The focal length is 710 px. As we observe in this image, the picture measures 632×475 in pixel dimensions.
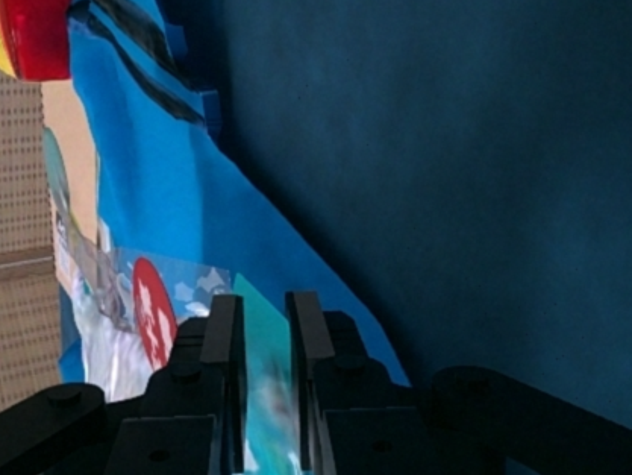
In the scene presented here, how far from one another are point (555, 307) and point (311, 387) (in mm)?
92

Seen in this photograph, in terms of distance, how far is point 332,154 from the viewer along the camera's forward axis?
0.842 feet

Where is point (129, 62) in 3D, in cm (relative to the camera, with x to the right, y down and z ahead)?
(-9.2, -8.6, 34.4)

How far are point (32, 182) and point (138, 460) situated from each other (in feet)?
4.69

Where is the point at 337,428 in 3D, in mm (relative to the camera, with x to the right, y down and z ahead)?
(3, 24, 89)

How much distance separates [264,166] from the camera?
0.30m

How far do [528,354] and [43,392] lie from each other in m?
0.13

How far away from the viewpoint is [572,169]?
17.6cm

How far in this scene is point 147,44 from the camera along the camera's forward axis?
323mm

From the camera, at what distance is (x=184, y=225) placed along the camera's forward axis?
0.38 m

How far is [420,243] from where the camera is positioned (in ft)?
0.74

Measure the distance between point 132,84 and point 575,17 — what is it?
0.24 metres

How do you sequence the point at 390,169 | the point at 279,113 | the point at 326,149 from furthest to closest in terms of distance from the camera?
the point at 279,113 > the point at 326,149 > the point at 390,169

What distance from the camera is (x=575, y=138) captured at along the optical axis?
174 millimetres

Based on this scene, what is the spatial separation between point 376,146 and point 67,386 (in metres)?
0.15

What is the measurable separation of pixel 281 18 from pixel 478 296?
13.1 centimetres

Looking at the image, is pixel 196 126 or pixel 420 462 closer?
pixel 420 462

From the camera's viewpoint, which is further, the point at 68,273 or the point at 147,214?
the point at 68,273

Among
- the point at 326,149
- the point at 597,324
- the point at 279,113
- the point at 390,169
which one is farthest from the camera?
the point at 279,113

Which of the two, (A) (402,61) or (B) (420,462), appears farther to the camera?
(A) (402,61)

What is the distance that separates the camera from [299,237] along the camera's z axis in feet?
0.89

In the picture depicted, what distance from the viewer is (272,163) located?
0.963 ft

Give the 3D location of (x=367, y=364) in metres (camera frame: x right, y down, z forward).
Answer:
(0.008, 0.021, 0.117)
